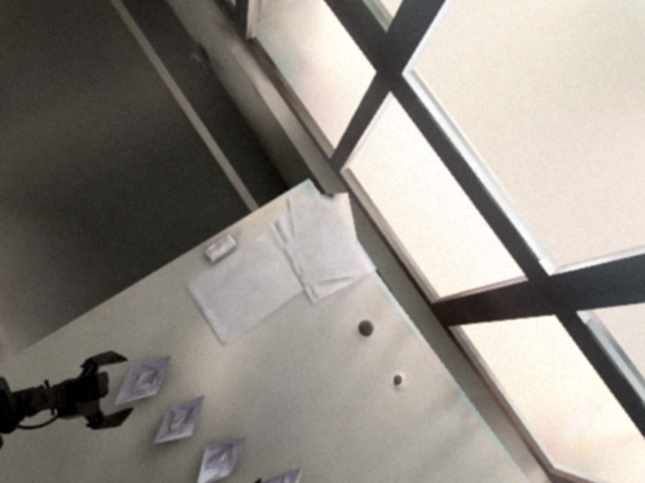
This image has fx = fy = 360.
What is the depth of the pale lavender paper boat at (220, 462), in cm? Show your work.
Physical size ≈ 8.6 cm
Edge pixels: (203, 454), (232, 468)
Apparent size = sqrt((232 - 203)^2 + (468 - 454)^2) = 32 px
Distance from the camera = focal length * physical size / apparent size = 360 * 8.6 / 32 = 96.8 cm
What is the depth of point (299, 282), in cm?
115.1
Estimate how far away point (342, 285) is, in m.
1.177
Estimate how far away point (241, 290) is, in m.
1.108
